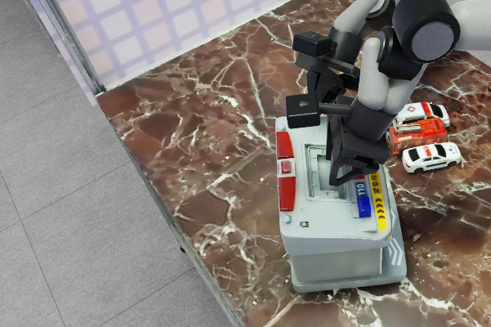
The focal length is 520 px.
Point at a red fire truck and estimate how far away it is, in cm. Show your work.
Location: (417, 129)
Endpoints: (389, 143), (445, 130)
Size in pixels = √((445 - 389)² + (143 - 130)²) = 57 px
Actual size ≈ 10.4 cm
Depth = focal length × actual size / size in pixels = 520 × 10.4 / 57 = 94.9 cm
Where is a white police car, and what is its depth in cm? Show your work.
Location: (413, 161)
Endpoints: (402, 162), (459, 151)
Size in pixels = √((459 - 402)² + (162 - 151)²) = 58 px
Actual size ≈ 10.4 cm
Depth = focal length × actual size / size in pixels = 520 × 10.4 / 58 = 93.2 cm
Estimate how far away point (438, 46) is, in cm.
57.0
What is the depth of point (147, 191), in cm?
198.8
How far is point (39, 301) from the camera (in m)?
1.764
